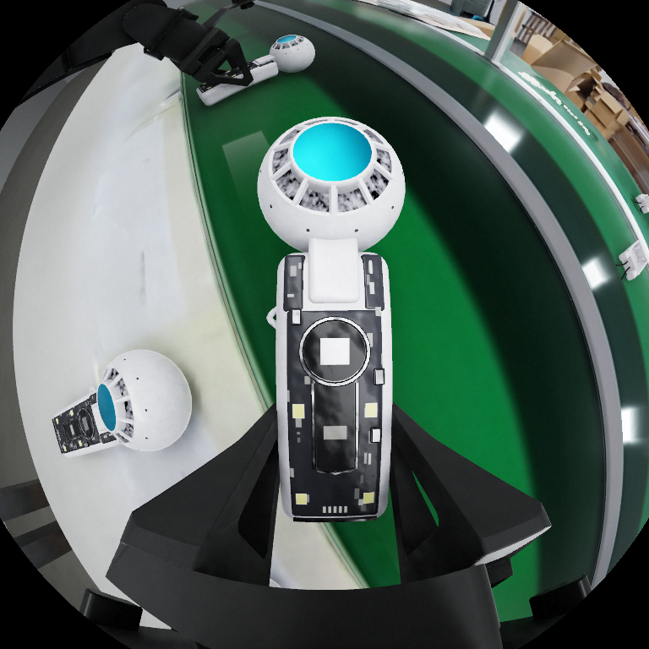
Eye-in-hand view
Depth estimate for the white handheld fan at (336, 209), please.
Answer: 8.3 cm
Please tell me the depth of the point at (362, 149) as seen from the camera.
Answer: 7.6 cm
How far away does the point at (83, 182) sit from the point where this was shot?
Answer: 21.6 cm
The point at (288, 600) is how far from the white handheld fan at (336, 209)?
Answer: 10.2 cm
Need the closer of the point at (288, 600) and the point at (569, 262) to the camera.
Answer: the point at (288, 600)
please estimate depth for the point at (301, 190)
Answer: 8.0 cm
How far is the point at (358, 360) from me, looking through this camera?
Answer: 9.1 cm
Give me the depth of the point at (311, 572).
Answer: 13.9 cm
